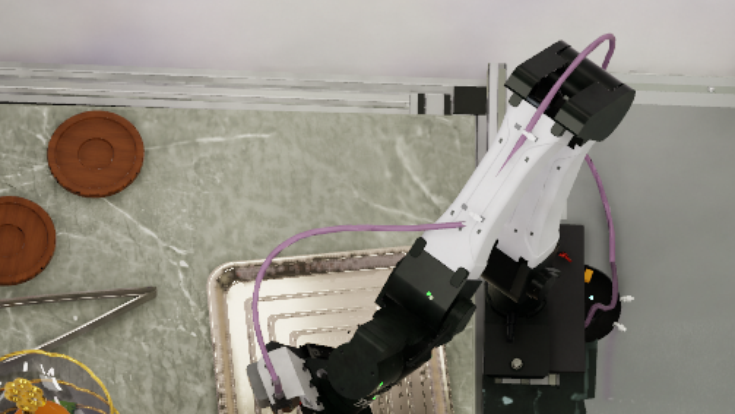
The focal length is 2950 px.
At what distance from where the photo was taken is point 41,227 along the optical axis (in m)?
3.280

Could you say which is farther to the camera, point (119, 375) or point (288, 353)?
point (119, 375)

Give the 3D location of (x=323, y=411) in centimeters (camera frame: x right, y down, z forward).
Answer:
(-4.4, 20.6, 297.1)

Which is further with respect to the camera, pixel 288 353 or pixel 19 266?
pixel 19 266

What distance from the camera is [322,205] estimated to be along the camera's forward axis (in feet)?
10.841

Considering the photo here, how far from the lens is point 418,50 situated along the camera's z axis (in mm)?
3383

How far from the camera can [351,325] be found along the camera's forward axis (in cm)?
323.4

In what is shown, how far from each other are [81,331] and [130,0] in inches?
15.04

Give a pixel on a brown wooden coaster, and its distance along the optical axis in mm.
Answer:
(86, 147), 3331 mm

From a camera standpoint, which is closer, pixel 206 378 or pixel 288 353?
pixel 288 353

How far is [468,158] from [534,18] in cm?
17.5

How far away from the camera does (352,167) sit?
3327 millimetres

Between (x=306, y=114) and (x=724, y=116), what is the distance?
0.477 m

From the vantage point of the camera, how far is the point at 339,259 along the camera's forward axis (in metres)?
3.259

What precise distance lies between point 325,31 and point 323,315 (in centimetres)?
33.8

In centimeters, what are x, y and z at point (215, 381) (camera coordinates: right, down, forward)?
(-16.4, 18.8, 318.9)

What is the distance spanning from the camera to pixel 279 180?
3.318m

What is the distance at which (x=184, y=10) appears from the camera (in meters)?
3.325
